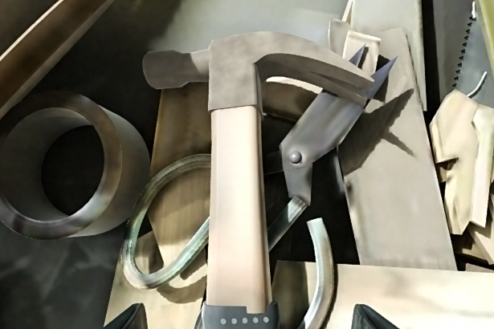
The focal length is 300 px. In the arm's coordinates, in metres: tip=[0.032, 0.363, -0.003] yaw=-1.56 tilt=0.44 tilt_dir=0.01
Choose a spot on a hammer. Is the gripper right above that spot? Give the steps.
Hammer: pixel (226, 318)
Where the gripper would land: (243, 275)
Error right in the image ~ -0.008 m
Error up in the image ~ -0.018 m
Image right, in the arm's axes = (cos(yaw), sin(yaw)) = (cos(-1.56), sin(-1.56)) = (0.011, -1.000)
Image up, in the arm's axes = (-sin(yaw), cos(yaw)) = (1.000, 0.011)
Move = error right * image right + error up * image up = -0.008 * (0.011, -1.000) + (-0.018) * (1.000, 0.011) = (-0.018, 0.008) m
New position = tip + move = (0.032, 0.363) + (-0.018, 0.008) = (0.014, 0.371) m
Distance to move = sqrt((-0.018)**2 + 0.008**2) = 0.01970 m
Lined up (within 0.02 m)? 0.01970 < 0.02, so yes
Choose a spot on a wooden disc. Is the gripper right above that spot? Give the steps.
Wooden disc: pixel (16, 79)
Where the gripper would land: (243, 275)
Error right in the image ~ -0.096 m
Error up in the image ~ 0.087 m
Image right, in the arm's axes = (cos(yaw), sin(yaw)) = (cos(-1.56), sin(-1.56)) = (0.011, -1.000)
Image up, in the arm's axes = (-sin(yaw), cos(yaw)) = (1.000, 0.011)
Move = error right * image right + error up * image up = -0.096 * (0.011, -1.000) + 0.087 * (1.000, 0.011) = (0.086, 0.097) m
New position = tip + move = (0.032, 0.363) + (0.086, 0.097) = (0.118, 0.460) m
Distance to move = sqrt(0.086**2 + 0.097**2) = 0.130 m
Lined up (within 0.02 m)? 0.130 >= 0.02, so no
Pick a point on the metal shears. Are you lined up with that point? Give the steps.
Metal shears: pixel (300, 145)
Where the gripper would land: (243, 275)
Error right in the image ~ 0.037 m
Error up in the image ~ 0.070 m
Image right, in the arm's axes = (cos(yaw), sin(yaw)) = (cos(-1.56), sin(-1.56)) = (0.011, -1.000)
Image up, in the arm's axes = (-sin(yaw), cos(yaw)) = (1.000, 0.011)
Move = error right * image right + error up * image up = 0.037 * (0.011, -1.000) + 0.070 * (1.000, 0.011) = (0.070, -0.036) m
New position = tip + move = (0.032, 0.363) + (0.070, -0.036) = (0.102, 0.327) m
Distance to move = sqrt(0.070**2 + (-0.036)**2) = 0.079 m
Lined up (within 0.02 m)? 0.079 >= 0.02, so no
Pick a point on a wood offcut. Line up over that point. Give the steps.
Wood offcut: pixel (352, 38)
Where the gripper would land: (243, 275)
Error right in the image ~ 0.076 m
Error up in the image ~ 0.144 m
Image right, in the arm's axes = (cos(yaw), sin(yaw)) = (cos(-1.56), sin(-1.56)) = (0.011, -1.000)
Image up, in the arm's axes = (-sin(yaw), cos(yaw)) = (1.000, 0.011)
Move = error right * image right + error up * image up = 0.076 * (0.011, -1.000) + 0.144 * (1.000, 0.011) = (0.145, -0.074) m
New position = tip + move = (0.032, 0.363) + (0.145, -0.074) = (0.177, 0.289) m
Distance to move = sqrt(0.145**2 + (-0.074)**2) = 0.163 m
Already lined up (within 0.02 m)? 0.163 >= 0.02, so no
